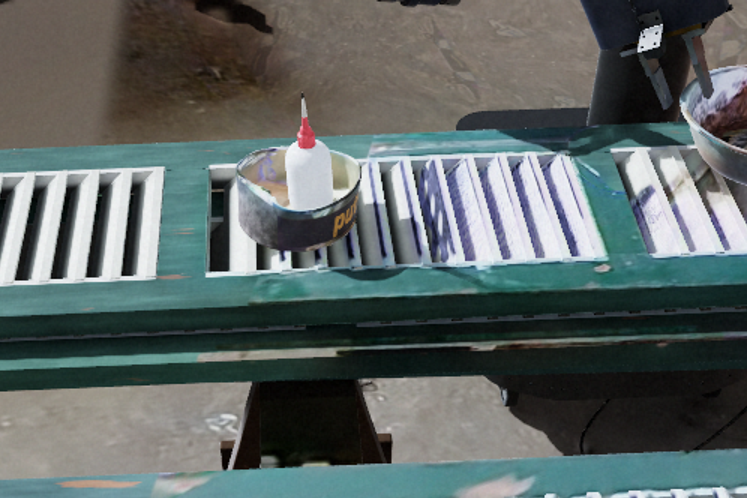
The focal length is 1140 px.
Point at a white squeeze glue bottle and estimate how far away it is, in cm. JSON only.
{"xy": [303, 167], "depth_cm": 135.5}
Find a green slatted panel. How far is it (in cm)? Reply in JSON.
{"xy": [102, 368], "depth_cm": 131.3}
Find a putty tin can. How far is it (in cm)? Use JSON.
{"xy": [270, 206], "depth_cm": 135.8}
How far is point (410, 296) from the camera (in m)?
1.329
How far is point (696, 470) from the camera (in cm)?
114.8
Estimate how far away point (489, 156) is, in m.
1.513
